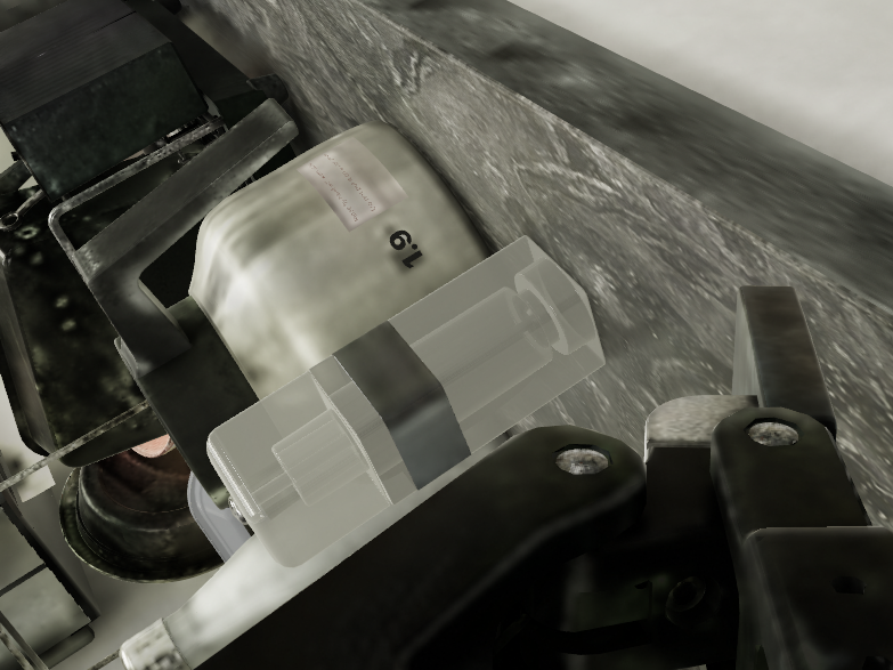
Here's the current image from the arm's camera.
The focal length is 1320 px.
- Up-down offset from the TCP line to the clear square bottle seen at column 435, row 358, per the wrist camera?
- 15.2cm down.
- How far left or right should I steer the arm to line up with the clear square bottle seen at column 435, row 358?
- 10.6cm left.
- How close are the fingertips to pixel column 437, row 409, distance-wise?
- Approx. 35.2cm.
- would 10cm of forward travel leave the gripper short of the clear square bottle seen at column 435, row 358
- Yep.
